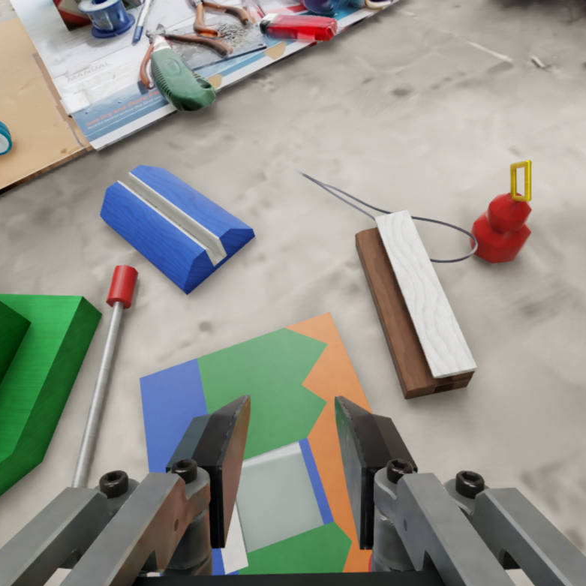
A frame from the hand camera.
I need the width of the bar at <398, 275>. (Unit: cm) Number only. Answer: 3.8
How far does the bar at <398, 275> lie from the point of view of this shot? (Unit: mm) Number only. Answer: 232
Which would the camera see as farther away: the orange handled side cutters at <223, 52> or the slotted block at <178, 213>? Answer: orange handled side cutters
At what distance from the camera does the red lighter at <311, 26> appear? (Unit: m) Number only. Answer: 0.401
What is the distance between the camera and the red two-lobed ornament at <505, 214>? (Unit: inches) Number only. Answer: 8.8
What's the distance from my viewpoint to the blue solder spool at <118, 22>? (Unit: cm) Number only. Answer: 48.0
